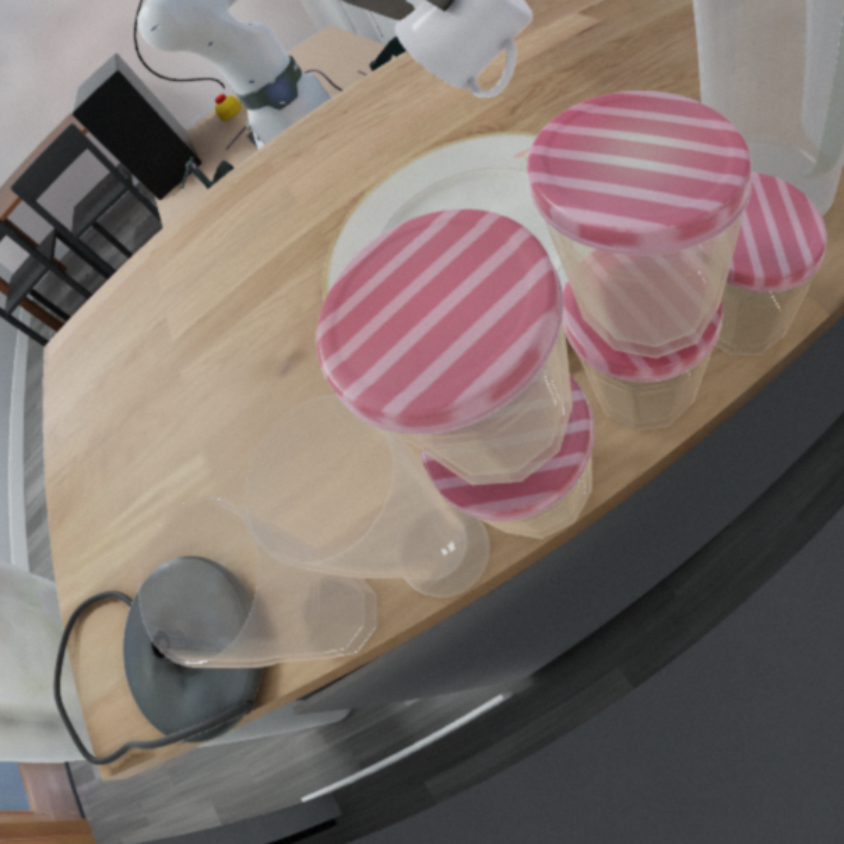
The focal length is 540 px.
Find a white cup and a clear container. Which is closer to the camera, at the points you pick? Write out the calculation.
White cup: at (442, 44), depth ~ 34.4 cm
Clear container: at (299, 474), depth ~ 24.5 cm
Compare the depths: 24.5 < 34.4
Closer to the camera: clear container
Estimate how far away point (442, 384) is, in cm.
15.3
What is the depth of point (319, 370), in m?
0.43
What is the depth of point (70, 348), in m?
0.63
